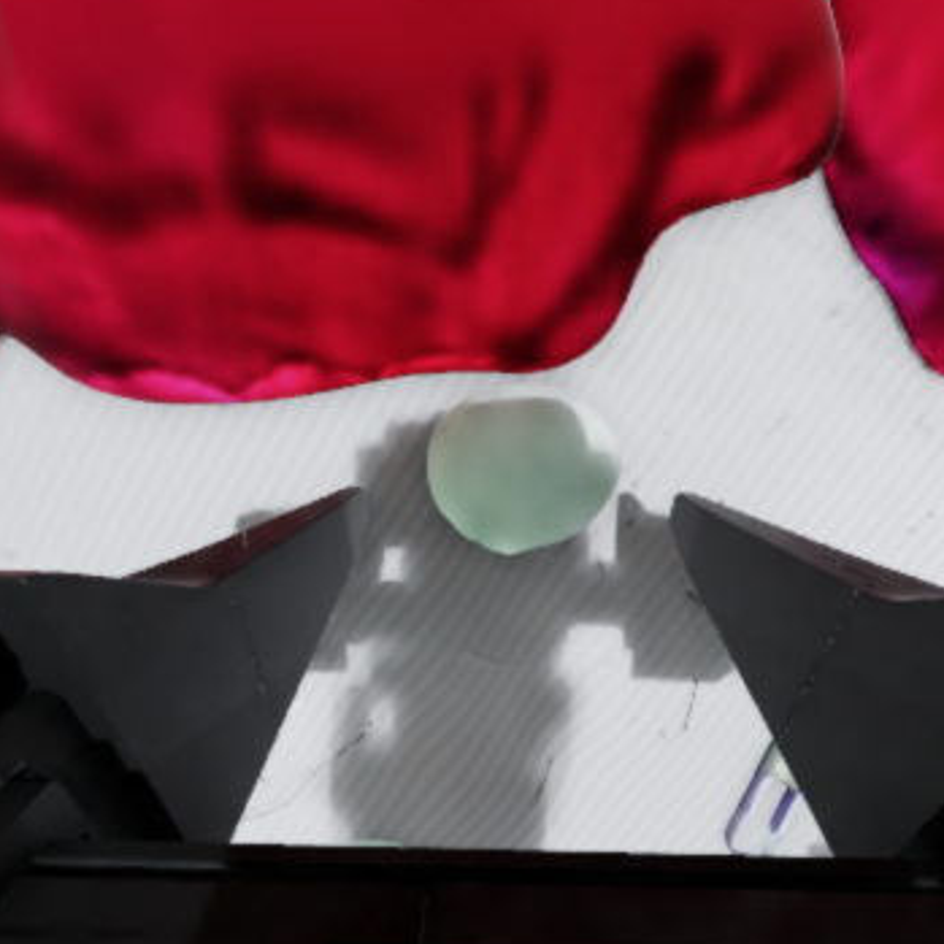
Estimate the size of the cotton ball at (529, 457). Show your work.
Actual span: about 5.5 cm
Edge pixels: (457, 529), (584, 403)
Apparent span = sqrt((584 - 457)^2 + (529 - 403)^2) = 179 px
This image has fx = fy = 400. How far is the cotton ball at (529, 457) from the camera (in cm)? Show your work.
Depth = focal length * actual span / apparent span = 400 * 5.5 / 179 = 12.3 cm
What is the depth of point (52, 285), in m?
0.123
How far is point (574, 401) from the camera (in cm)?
11.8
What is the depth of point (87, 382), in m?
0.143
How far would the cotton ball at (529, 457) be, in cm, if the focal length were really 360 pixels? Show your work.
Depth = focal length * actual span / apparent span = 360 * 5.5 / 179 = 11.1 cm
